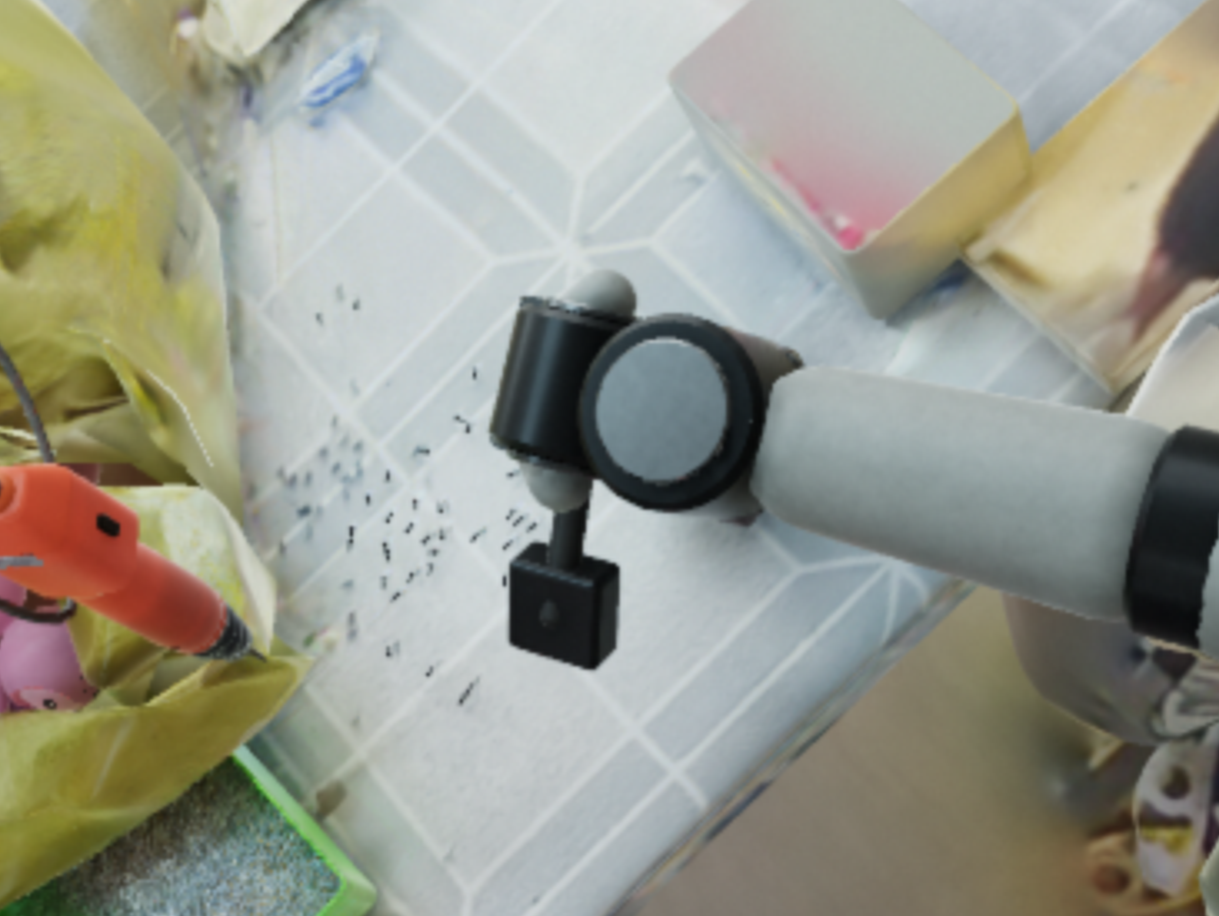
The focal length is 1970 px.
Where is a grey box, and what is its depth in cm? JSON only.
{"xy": [877, 98], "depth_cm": 89.3}
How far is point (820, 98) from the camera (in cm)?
90.3
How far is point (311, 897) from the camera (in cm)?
91.1
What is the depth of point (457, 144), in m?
1.055
